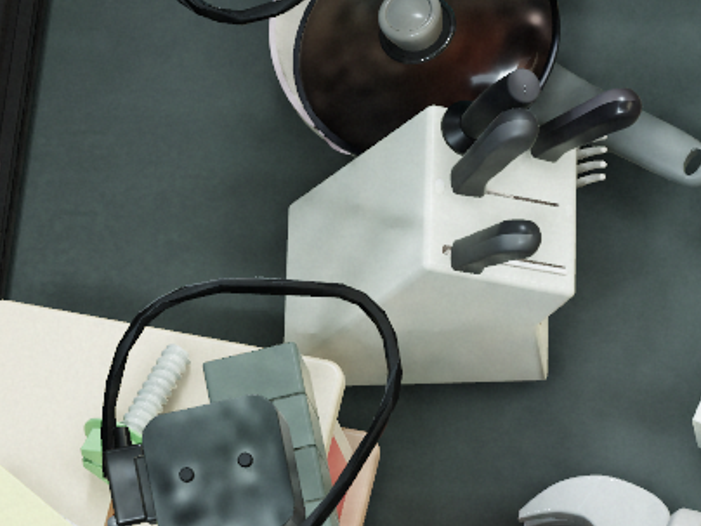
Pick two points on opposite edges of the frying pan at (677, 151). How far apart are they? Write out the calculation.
Physical span ≈ 2.1 cm
Opposite edges: (647, 169), (668, 123)
Apparent span = √((668 − 647)² + (169 − 123)²) = 51 px
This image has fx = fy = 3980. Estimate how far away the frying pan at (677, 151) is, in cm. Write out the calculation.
Distance = focal length × physical span ÷ apparent span = 3980 × 2.1 ÷ 51 = 163.9 cm
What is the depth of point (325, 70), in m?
1.680
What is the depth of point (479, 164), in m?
1.533
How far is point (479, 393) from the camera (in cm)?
167.2
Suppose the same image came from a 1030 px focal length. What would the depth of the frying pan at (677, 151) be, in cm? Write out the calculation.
Distance = focal length × physical span ÷ apparent span = 1030 × 2.1 ÷ 51 = 42.4 cm
